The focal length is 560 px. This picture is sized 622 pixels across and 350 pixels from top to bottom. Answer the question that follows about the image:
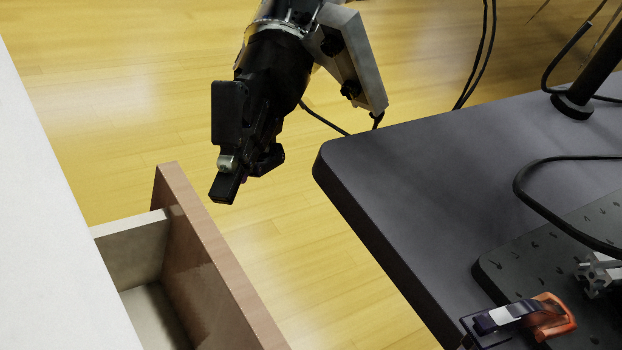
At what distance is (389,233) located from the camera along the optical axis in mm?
418

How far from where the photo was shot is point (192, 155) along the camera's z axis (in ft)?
5.461

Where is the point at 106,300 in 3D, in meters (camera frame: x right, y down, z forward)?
(-0.123, 0.075, 0.339)

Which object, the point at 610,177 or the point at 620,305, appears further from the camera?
the point at 610,177

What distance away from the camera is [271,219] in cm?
157.9

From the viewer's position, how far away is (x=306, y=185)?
1.716m

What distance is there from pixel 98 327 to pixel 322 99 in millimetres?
1779

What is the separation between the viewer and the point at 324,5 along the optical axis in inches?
20.48

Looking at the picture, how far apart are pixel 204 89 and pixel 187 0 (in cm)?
57.6

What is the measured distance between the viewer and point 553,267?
1.391ft

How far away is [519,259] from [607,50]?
0.951 feet

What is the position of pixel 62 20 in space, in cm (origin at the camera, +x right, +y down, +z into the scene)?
(-85.5, -53.2, 193.7)

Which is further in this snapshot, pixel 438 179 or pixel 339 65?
pixel 339 65

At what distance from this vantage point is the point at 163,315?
1.714ft

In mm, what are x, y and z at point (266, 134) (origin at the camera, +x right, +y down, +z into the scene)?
(-43, -39, 544)

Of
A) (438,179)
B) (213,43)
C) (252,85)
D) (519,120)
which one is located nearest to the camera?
(438,179)

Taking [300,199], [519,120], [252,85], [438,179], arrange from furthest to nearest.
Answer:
[300,199] > [519,120] > [252,85] > [438,179]

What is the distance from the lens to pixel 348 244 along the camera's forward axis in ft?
5.240

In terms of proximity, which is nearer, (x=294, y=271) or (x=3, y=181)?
(x=3, y=181)

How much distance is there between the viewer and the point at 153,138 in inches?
65.55

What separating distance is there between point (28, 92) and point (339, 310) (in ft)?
3.596

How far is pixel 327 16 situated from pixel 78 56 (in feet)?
5.068

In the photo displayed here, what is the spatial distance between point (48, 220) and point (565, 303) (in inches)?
14.11
